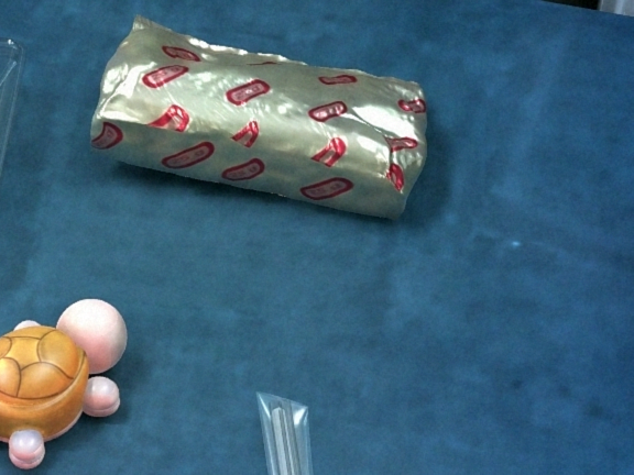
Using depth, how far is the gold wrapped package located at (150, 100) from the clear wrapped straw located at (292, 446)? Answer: 189 millimetres
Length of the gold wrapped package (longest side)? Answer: 149 millimetres
